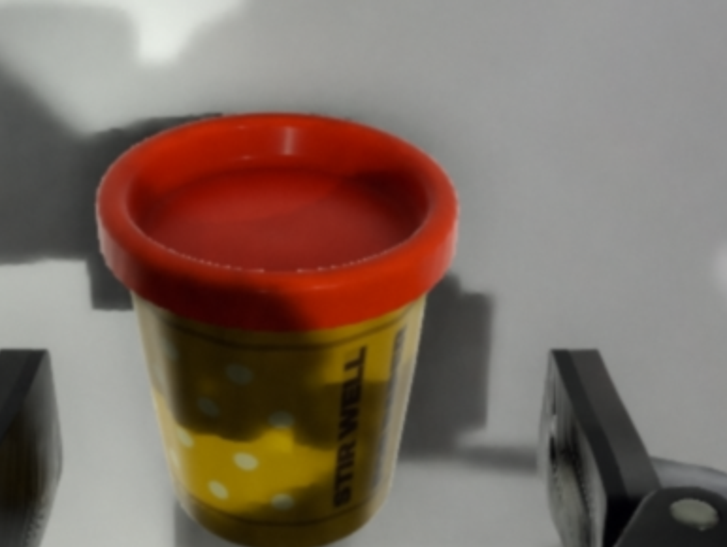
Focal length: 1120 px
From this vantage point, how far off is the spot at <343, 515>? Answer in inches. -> 6.8 inches
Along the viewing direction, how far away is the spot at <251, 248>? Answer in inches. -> 6.2 inches
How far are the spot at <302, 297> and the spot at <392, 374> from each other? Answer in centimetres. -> 2.7 centimetres
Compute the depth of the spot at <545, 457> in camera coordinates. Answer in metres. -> 0.162 metres
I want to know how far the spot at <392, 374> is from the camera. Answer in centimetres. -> 16.1 centimetres
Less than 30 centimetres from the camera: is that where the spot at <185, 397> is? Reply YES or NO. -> YES
